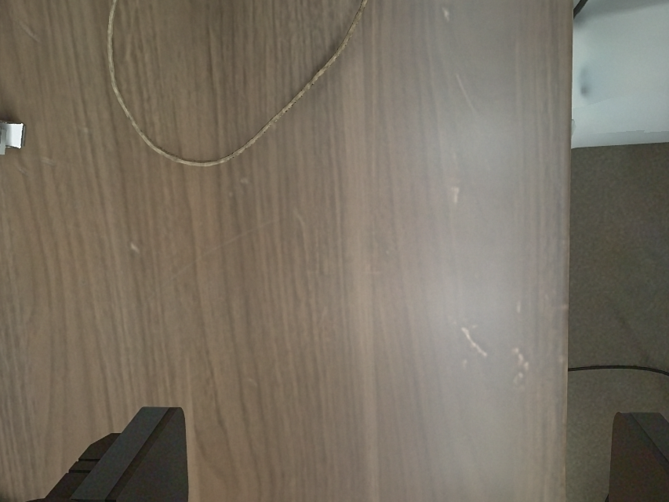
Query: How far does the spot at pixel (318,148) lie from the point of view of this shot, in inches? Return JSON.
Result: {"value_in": 16.6}
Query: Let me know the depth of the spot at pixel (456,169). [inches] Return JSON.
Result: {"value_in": 16.4}
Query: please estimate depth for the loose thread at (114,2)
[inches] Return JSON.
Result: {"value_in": 16.2}
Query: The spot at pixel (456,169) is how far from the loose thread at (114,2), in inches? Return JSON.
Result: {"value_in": 7.7}
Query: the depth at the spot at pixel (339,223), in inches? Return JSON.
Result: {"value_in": 16.9}
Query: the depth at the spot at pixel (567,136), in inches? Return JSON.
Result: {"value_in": 16.1}
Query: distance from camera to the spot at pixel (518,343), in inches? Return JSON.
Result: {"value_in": 17.1}
